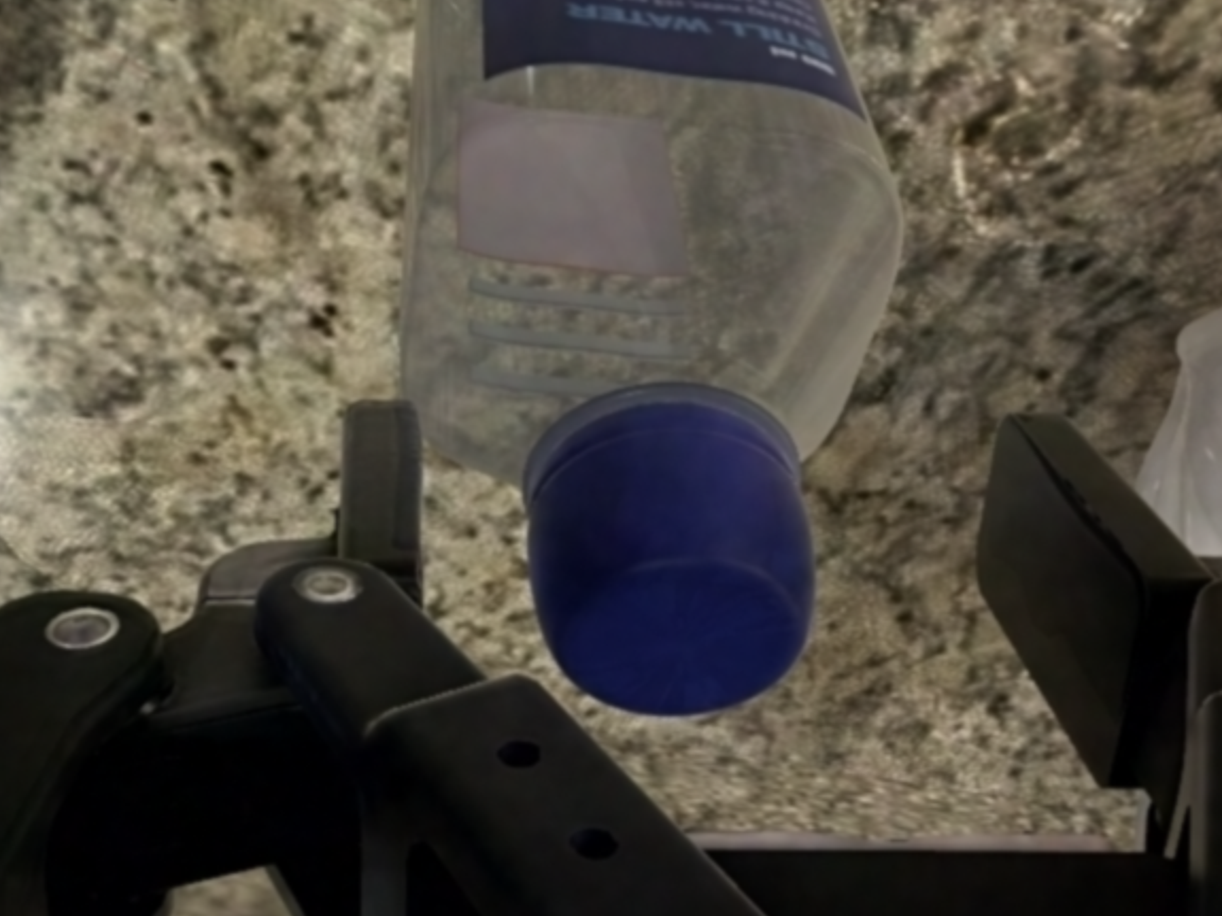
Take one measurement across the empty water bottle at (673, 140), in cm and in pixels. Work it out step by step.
True size ≈ 6.0 cm
Edge pixels: (410, 126), (884, 152)
Apparent size = √((884 - 410)² + (152 - 126)²) = 475 px
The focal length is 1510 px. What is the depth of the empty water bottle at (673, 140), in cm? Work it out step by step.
Depth = focal length · true size / apparent size = 1510 · 6.0 / 475 = 19.1 cm
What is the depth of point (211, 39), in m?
0.318
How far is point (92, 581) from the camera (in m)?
0.432
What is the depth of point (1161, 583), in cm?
12.8
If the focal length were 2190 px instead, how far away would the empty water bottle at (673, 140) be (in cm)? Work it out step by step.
Depth = focal length · true size / apparent size = 2190 · 6.0 / 475 = 27.7 cm
